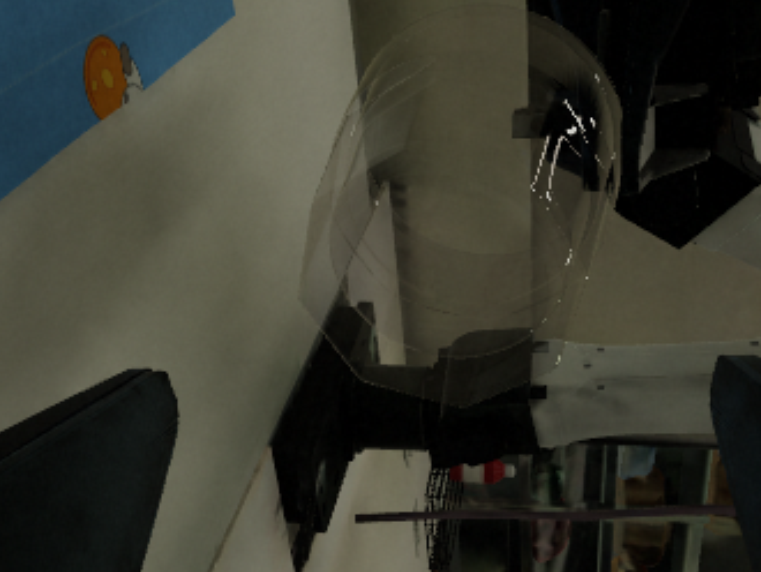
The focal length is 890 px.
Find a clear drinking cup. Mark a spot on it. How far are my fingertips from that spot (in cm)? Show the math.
Where the fingertips would meet: pixel (440, 350), depth: about 14.2 cm
Clear drinking cup: pixel (476, 128), depth: about 19.3 cm
Forward = object depth - fingertip depth = 19.3 - 14.2 = 5.1 cm
Right of the fingertips: about 0.7 cm
Down from the fingertips: about -4.4 cm
Straight-line distance = sqrt(forward^2 + right^2 + down^2) = sqrt(5.1^2 + 0.7^2 + (-4.4)^2) = 6.8 cm
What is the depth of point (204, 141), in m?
0.45
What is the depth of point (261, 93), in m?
0.54
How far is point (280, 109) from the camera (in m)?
0.57
